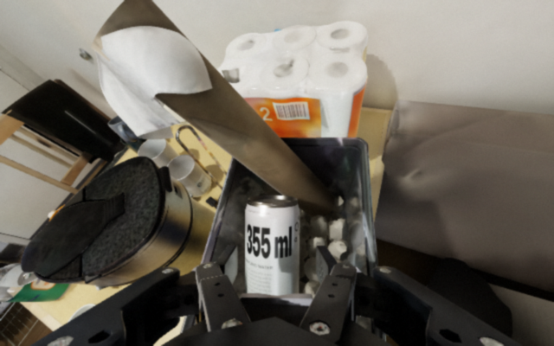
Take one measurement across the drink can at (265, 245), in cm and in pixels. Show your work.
Real size ~ 5.4 cm
Opposite edges: (245, 245), (299, 245)
Apparent size = 299 - 245 = 54 px
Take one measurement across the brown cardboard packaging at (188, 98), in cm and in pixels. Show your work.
Real size ~ 26.4 cm
Opposite edges: (96, 34), (334, 200)
Apparent size = sqrt((334 - 96)**2 + (200 - 34)**2) = 290 px
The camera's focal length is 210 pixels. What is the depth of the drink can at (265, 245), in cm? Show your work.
Distance = focal length * real size / apparent size = 210 * 5.4 / 54 = 21.0 cm
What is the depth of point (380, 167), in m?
0.59
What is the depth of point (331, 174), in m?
0.28
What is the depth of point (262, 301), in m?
0.09
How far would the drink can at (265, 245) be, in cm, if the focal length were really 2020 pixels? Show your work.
Distance = focal length * real size / apparent size = 2020 * 5.4 / 54 = 202.0 cm
